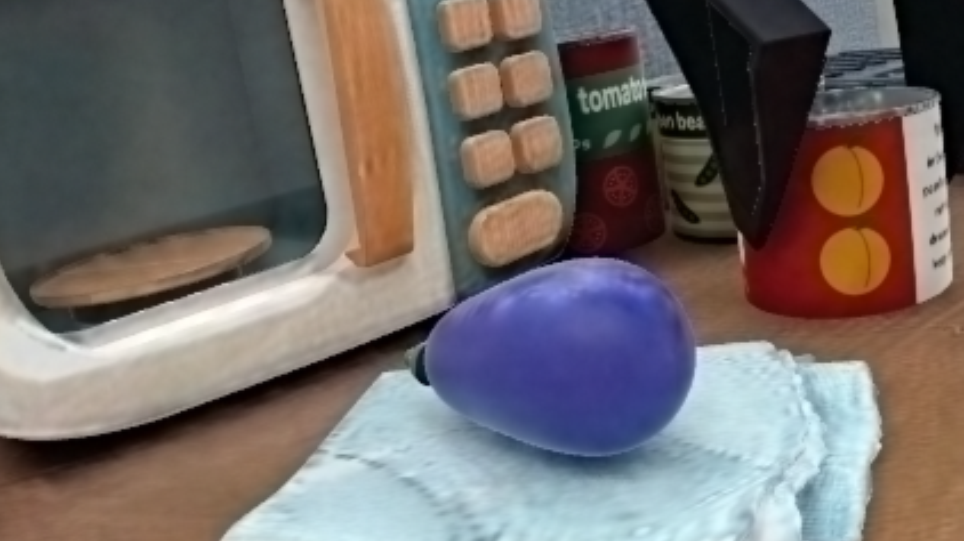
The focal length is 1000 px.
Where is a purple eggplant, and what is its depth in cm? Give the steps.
Pixel: (553, 327)
Edges: (517, 276), (599, 456)
Apparent size = sqrt((599 - 517)^2 + (456 - 276)^2) = 198 px
Actual size ≈ 3.9 cm
Depth = focal length * actual size / apparent size = 1000 * 3.9 / 198 = 19.7 cm
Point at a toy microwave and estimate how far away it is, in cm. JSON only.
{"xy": [275, 197], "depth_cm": 29.3}
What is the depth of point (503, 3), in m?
0.320
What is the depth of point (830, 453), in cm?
18.5
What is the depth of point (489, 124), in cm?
32.7
